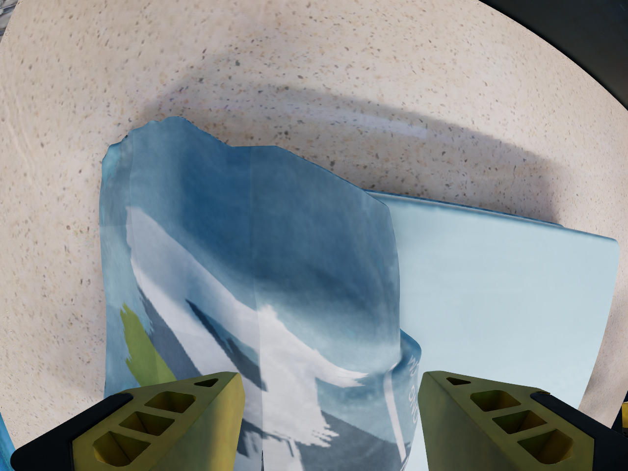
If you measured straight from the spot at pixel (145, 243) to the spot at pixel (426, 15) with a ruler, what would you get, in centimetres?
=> Around 27.4 centimetres.
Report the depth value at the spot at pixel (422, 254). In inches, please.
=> Its depth is about 5.2 inches.
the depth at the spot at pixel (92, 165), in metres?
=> About 0.171 metres from the camera.
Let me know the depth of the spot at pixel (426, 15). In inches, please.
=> It's 8.3 inches away.
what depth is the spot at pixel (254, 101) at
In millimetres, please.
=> Somewhere near 191 millimetres.
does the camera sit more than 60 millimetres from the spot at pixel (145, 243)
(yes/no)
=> Yes
